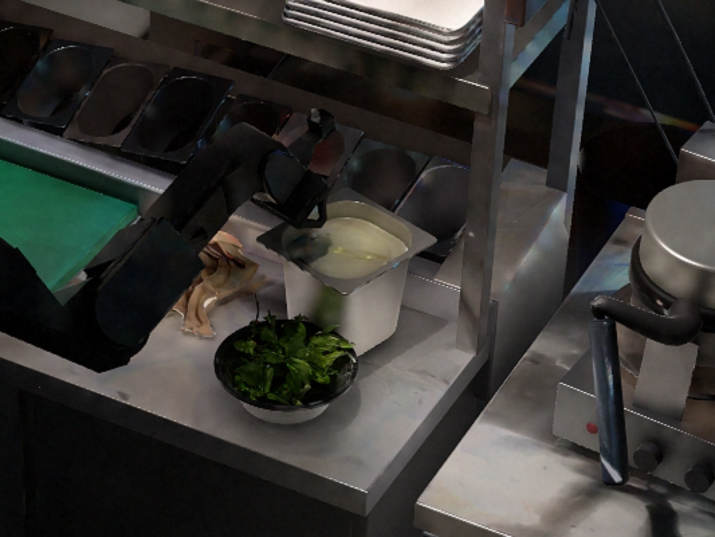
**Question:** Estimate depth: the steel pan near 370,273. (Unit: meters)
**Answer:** About 3.15 meters

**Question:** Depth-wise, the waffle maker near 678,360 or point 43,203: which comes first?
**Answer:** The waffle maker near 678,360

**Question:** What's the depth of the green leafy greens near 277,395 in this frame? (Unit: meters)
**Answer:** About 3.14 meters

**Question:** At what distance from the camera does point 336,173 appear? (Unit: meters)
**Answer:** About 3.44 meters

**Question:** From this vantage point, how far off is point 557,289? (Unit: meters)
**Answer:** About 3.50 meters

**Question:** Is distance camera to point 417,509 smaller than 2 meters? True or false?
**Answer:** False

